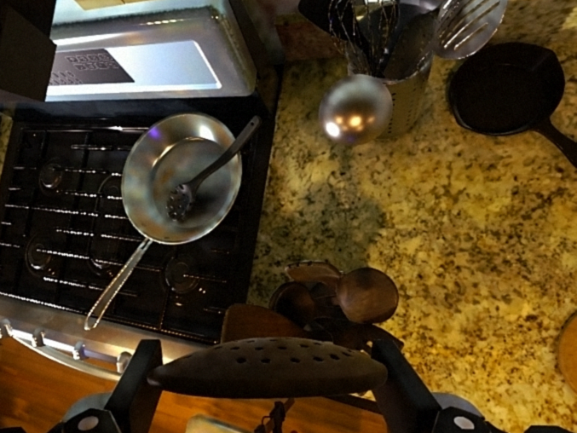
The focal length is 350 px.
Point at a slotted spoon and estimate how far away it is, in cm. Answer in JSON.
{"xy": [305, 366], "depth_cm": 9.2}
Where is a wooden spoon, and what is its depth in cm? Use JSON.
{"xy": [360, 292], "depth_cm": 43.3}
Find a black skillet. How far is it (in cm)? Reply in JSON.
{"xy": [503, 83], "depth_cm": 58.4}
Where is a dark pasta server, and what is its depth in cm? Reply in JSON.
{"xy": [179, 207], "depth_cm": 73.2}
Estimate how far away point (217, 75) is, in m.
0.56
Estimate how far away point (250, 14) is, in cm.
64.6
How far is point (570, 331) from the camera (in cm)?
50.9
